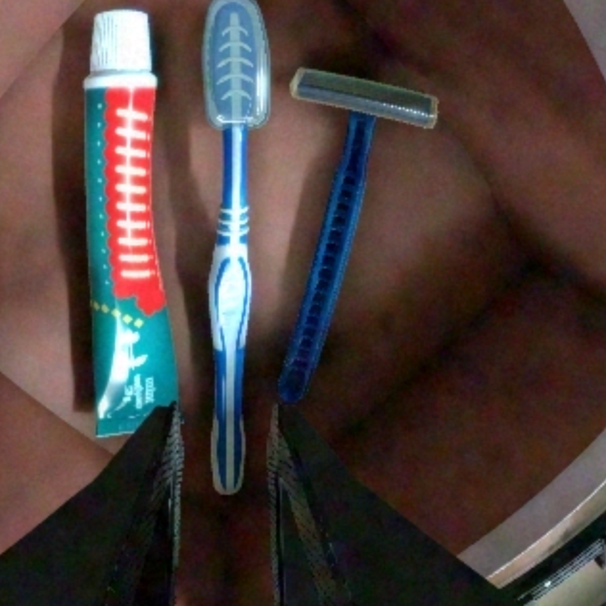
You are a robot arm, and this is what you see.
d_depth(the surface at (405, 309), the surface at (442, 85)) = 47 mm
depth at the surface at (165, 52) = 111 mm
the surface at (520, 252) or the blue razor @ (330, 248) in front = the blue razor @ (330, 248)
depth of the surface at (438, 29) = 97 mm
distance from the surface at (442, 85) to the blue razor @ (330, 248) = 64 mm
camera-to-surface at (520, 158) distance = 119 mm
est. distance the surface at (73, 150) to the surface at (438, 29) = 113 mm
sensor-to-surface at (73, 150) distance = 116 mm
